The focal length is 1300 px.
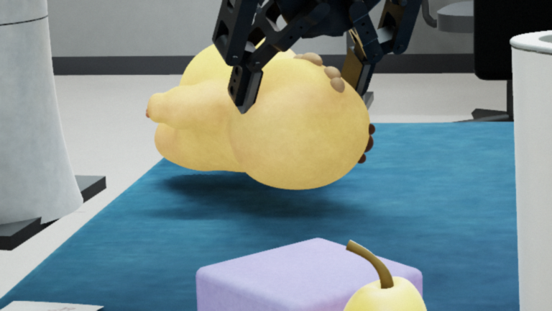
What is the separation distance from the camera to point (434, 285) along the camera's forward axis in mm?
762

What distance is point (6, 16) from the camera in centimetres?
88.8

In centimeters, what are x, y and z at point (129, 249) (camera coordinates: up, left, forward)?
(-6.2, 9.6, 85.4)

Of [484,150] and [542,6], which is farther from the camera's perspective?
[542,6]

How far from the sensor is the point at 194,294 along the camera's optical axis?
29.92 inches

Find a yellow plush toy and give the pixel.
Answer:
(290,115)

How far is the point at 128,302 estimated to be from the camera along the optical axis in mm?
751

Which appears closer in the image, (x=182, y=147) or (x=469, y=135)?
(x=182, y=147)

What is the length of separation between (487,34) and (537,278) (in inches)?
67.72

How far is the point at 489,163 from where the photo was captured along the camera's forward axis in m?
1.06

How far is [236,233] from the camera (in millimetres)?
883

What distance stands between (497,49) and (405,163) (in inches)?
48.28

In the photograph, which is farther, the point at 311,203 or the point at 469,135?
the point at 469,135

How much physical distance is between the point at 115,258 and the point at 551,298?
356 mm

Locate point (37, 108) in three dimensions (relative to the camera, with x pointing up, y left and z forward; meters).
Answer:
(0.033, 0.168, 0.916)

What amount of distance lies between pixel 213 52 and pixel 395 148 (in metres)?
0.23

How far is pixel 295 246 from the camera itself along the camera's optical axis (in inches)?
22.99

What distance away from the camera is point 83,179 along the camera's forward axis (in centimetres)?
101.7
